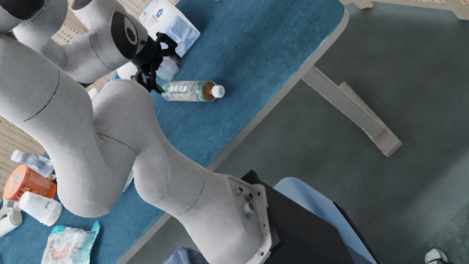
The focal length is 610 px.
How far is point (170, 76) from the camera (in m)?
1.75
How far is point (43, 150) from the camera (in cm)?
275.6
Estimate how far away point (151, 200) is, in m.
1.12
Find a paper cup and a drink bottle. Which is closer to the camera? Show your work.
Paper cup: at (47, 205), depth: about 176.9 cm
Drink bottle: at (195, 92), depth: about 154.2 cm
Comparison: 154.2 < 176.9
Closer: drink bottle
